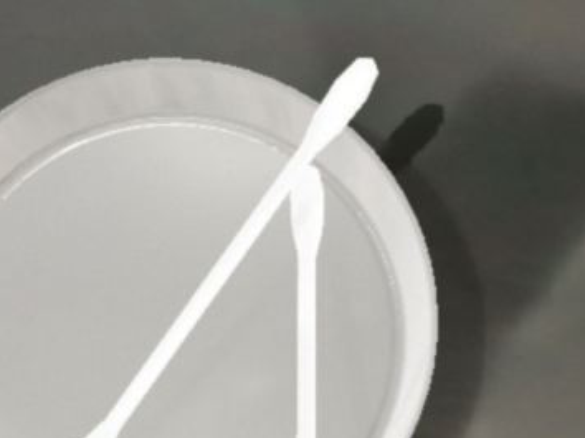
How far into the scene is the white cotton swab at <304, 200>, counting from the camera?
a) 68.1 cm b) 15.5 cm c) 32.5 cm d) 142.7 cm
b) 15.5 cm
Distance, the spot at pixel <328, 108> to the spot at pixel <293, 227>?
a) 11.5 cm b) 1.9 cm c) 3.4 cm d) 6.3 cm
b) 1.9 cm
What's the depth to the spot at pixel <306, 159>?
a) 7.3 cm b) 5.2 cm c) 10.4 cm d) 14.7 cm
d) 14.7 cm
